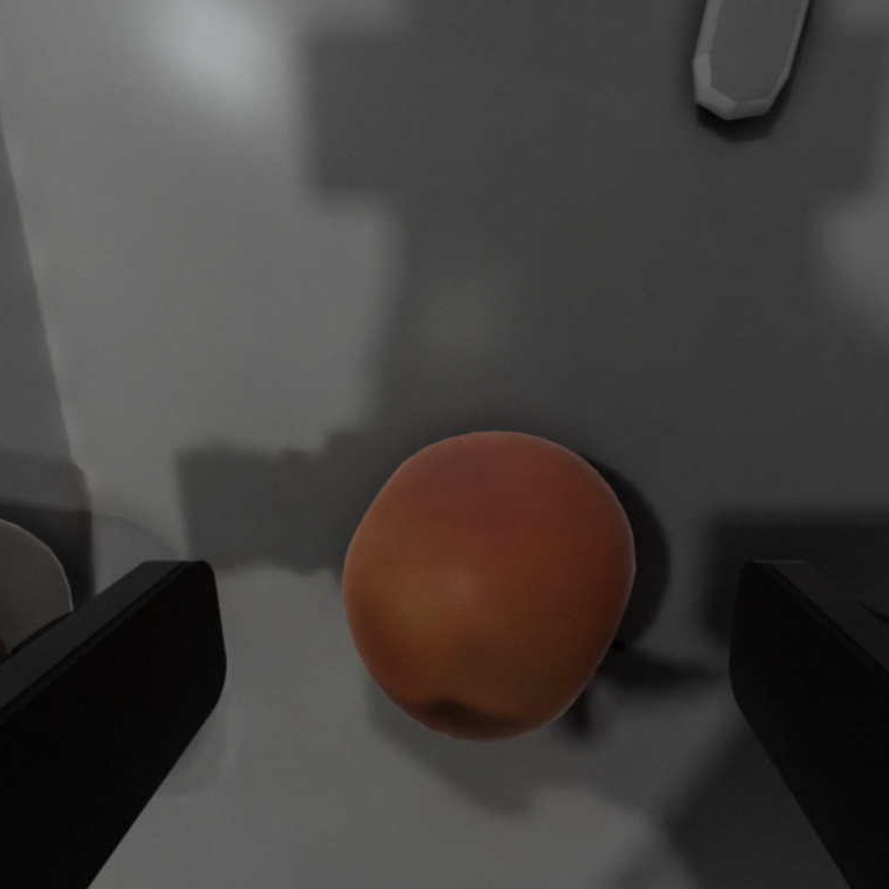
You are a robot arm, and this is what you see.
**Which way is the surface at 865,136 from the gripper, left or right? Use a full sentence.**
To grasp the surface at 865,136, the jaws have to slide right.

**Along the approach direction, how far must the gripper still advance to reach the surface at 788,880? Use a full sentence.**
Only counting the approach direction, the surface at 788,880 is forward of the fingertip plane by 3.5cm.

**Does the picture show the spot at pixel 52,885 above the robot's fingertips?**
No.

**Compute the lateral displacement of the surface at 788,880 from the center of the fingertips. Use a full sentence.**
I need to move sideways to line up with the surface at 788,880, and the move is 7.6cm right.

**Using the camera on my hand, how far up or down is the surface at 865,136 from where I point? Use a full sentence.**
In tool coordinates, the vertical delta from the gripper's pointing axis to the surface at 865,136 is 7.1cm up.

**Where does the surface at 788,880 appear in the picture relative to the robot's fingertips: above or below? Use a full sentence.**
The surface at 788,880 appears below the robot's fingertips in the picture.

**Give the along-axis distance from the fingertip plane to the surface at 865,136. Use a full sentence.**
The surface at 865,136 lies ahead of the gripper tips, along the gripper axis, by 3.3cm.

